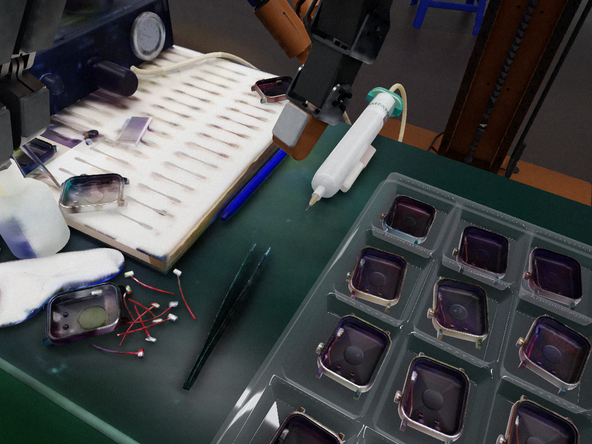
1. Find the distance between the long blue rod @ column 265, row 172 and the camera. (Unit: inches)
15.7 inches
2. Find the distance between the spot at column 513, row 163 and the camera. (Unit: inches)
36.3 inches
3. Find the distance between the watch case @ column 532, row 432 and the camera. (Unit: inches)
10.1 inches
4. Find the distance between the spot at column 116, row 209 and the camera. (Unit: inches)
13.8 inches
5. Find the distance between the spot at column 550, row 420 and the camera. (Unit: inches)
10.3 inches
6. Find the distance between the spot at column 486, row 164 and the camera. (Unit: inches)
39.1 inches
